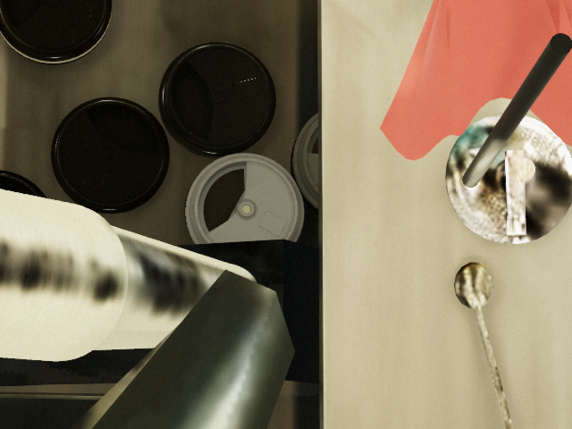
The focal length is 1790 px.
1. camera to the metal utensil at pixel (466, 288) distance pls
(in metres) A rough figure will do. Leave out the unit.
1.11
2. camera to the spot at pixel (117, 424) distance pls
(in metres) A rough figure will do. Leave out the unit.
0.89
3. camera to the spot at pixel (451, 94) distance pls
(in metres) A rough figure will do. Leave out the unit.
0.97
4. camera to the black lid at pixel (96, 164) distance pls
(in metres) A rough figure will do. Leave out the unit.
1.40
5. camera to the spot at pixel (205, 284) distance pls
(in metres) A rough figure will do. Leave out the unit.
1.11
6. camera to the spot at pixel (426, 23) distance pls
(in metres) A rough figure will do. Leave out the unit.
0.89
